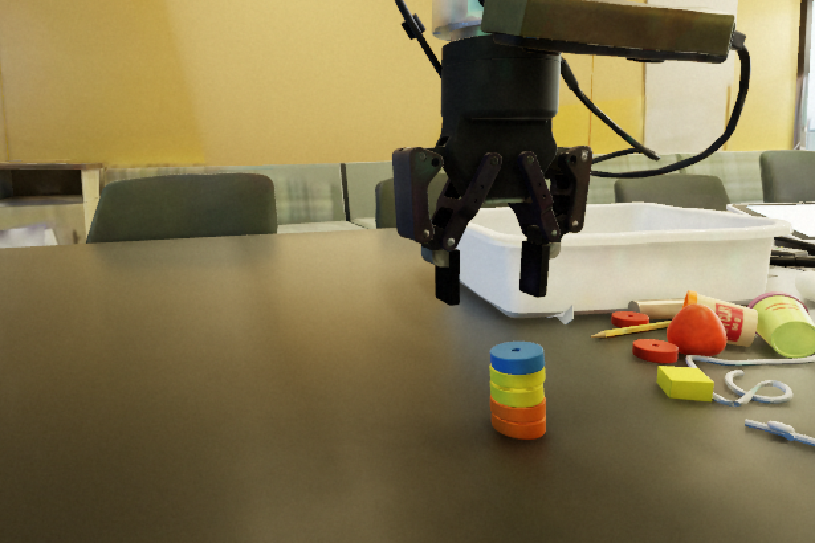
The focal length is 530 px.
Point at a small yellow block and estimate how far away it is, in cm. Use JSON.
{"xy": [687, 384], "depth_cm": 39.2}
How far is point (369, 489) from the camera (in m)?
0.295
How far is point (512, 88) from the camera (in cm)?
31.2
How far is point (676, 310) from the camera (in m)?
0.576
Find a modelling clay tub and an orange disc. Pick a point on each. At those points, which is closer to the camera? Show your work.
Modelling clay tub: at (794, 327), depth ~ 46.4 cm
Orange disc: at (513, 416), depth ~ 34.2 cm
Comparison: 34.2 < 46.4
Closer to the camera: orange disc
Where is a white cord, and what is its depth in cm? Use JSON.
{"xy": [781, 386], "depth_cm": 39.5}
